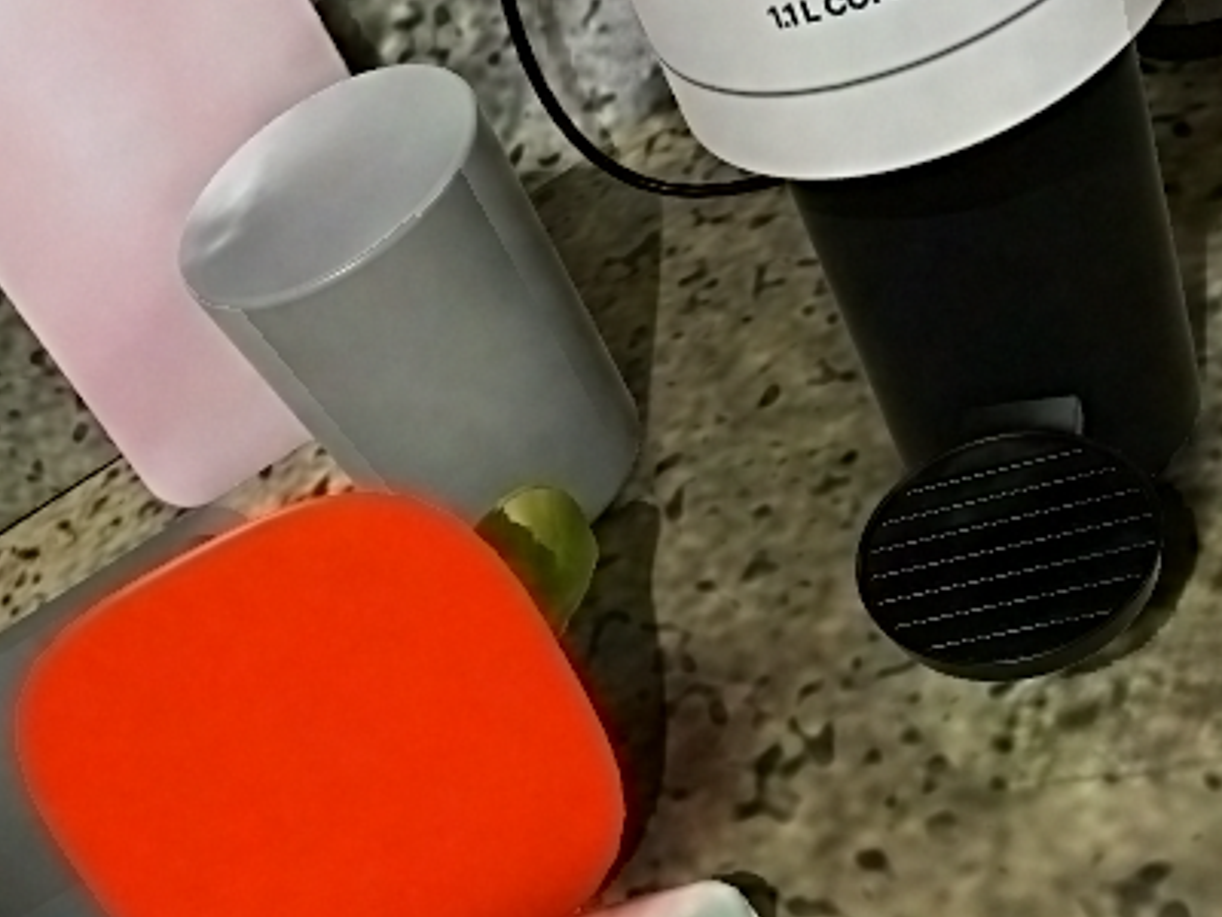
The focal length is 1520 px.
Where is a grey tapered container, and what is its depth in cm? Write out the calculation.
Location: (389, 319)
Edges: (281, 397), (557, 253)
Apparent span = sqrt((557 - 281)^2 + (397 - 253)^2) = 311 px
Physical span: about 12.3 cm
Distance from the camera = focal length * physical span / apparent span = 1520 * 12.3 / 311 = 60.1 cm
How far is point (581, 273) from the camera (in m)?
0.77
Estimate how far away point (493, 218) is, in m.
0.56
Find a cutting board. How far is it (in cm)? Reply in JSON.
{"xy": [7, 96], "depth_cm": 69.0}
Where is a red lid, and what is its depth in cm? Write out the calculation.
Location: (432, 793)
Edges: (94, 893), (552, 635)
Apparent span = sqrt((552 - 94)^2 + (893 - 635)^2) = 526 px
Physical span: about 18.4 cm
Distance from the camera = focal length * physical span / apparent span = 1520 * 18.4 / 526 = 53.2 cm
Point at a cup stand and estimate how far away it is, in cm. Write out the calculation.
Location: (1064, 530)
Edges: (907, 656), (1114, 449)
Apparent span = sqrt((1114 - 907)^2 + (656 - 449)^2) = 293 px
Physical span: about 9.4 cm
Distance from the camera = focal length * physical span / apparent span = 1520 * 9.4 / 293 = 48.8 cm
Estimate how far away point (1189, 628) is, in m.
0.50
